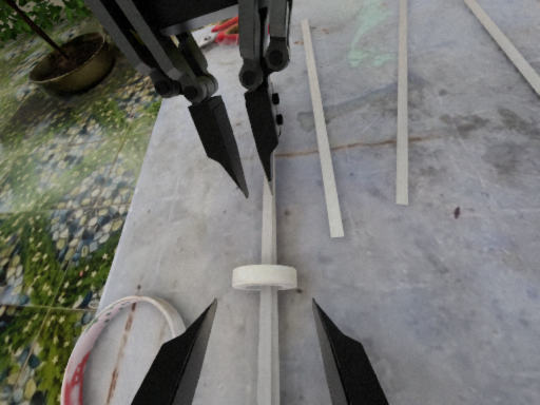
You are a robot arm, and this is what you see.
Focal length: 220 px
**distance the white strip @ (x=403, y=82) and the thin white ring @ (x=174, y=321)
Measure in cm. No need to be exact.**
They're about 28cm apart.

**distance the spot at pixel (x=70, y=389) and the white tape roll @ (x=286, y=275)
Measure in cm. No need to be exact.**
They're about 17cm apart.

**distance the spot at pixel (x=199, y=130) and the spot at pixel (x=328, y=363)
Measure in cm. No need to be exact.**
They're about 12cm apart.

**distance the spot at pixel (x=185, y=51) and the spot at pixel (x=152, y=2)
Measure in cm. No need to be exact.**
They're about 2cm apart.

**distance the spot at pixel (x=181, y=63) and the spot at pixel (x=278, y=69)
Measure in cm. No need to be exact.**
They're about 4cm apart.

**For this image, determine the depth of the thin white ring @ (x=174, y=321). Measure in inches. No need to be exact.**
6in from the camera.

